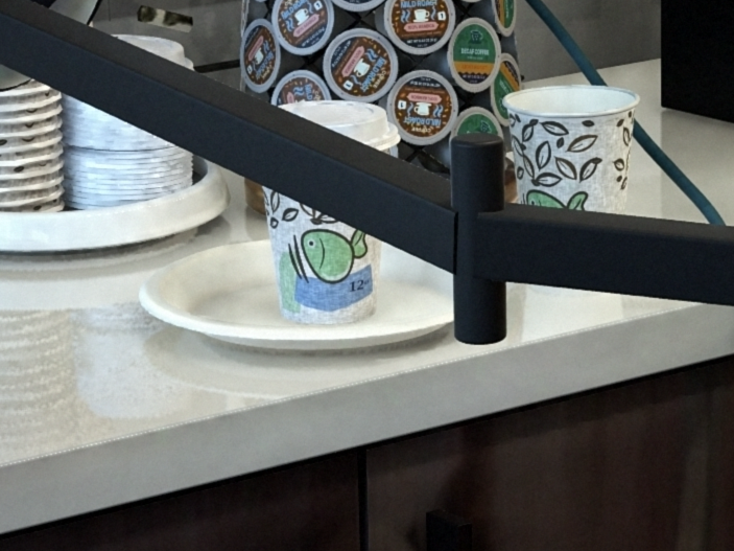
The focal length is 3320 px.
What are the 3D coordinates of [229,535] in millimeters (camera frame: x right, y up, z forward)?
(-79, -149, 1904)

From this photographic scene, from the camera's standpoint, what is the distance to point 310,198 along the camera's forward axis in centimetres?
117.7

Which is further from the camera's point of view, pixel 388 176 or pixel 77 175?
pixel 77 175

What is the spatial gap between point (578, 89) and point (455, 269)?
105.2 cm

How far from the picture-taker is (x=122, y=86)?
1272mm

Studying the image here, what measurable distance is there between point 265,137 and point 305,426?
2.365ft

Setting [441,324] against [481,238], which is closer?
[481,238]

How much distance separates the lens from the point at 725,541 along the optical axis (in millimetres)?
2139

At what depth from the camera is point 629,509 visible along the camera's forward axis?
6.838 feet

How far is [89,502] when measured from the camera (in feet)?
5.98

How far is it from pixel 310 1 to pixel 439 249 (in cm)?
113.7

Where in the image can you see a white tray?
(178,212)

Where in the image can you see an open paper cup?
(555, 123)

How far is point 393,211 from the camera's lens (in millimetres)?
1136

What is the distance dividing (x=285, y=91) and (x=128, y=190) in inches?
4.99

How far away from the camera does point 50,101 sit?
2.22m

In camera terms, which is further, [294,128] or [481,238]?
[294,128]

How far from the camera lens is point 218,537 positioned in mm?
1900

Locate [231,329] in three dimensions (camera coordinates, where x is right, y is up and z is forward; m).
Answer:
(-0.080, -0.032, 1.959)
